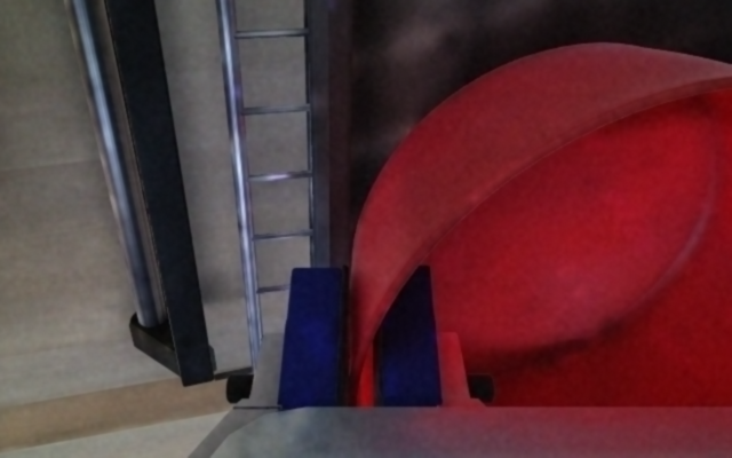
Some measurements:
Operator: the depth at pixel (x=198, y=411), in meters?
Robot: Approx. 0.380 meters.
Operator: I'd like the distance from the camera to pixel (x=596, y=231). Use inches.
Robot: Approx. 6.8 inches.
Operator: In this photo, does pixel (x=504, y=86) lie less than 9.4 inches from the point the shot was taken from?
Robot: Yes.
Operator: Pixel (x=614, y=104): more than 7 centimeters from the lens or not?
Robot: Yes.
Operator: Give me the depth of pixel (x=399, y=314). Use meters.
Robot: Approx. 0.124 meters.
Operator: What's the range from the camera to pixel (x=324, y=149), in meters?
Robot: Approx. 0.148 meters.
